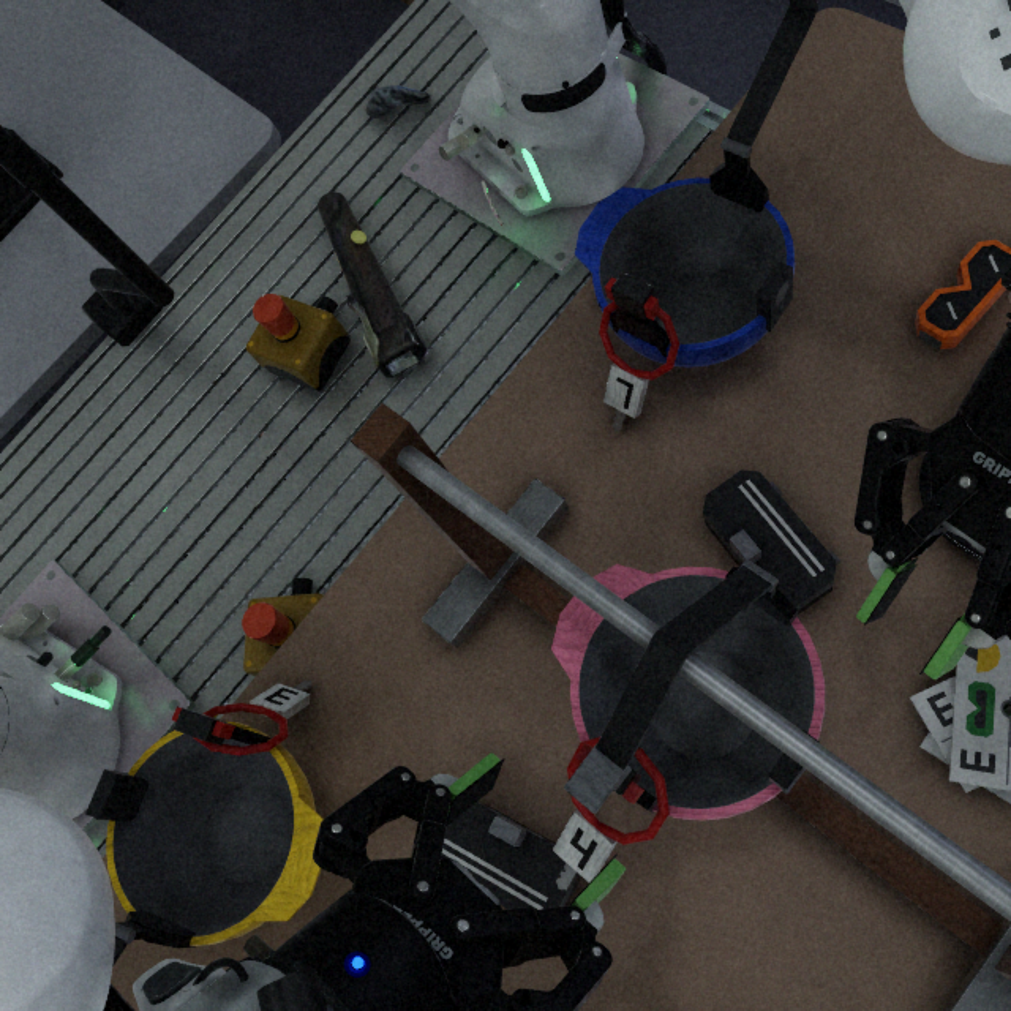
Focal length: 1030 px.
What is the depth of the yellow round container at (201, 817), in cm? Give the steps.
Actual size ≈ 16.9 cm
Edges: (177, 706), (228, 939)
Size in pixels = √((228 - 177)² + (939 - 706)²) = 239 px
Distance = focal length · actual size / size in pixels = 1030 · 16.9 / 239 = 72.8 cm
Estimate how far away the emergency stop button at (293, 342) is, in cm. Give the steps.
Actual size ≈ 8.4 cm
Edges: (281, 375), (309, 305)
Size in pixels = √((309 - 281)² + (375 - 305)²) = 75 px
Distance = focal length · actual size / size in pixels = 1030 · 8.4 / 75 = 115.4 cm
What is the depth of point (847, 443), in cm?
82.2
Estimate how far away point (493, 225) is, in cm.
111.4
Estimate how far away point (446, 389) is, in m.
1.072
